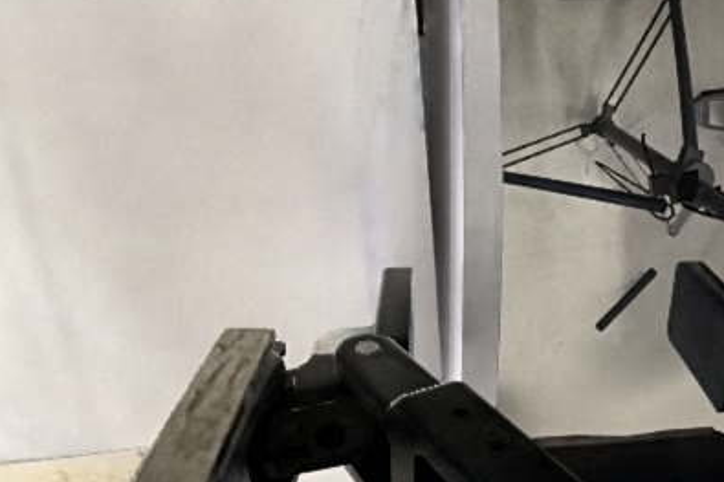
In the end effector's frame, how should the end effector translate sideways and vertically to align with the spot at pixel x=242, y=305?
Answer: You'd move 8.7 centimeters left and 2.3 centimeters down.
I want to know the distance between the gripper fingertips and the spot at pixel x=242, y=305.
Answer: 9.7 centimeters in a straight line.
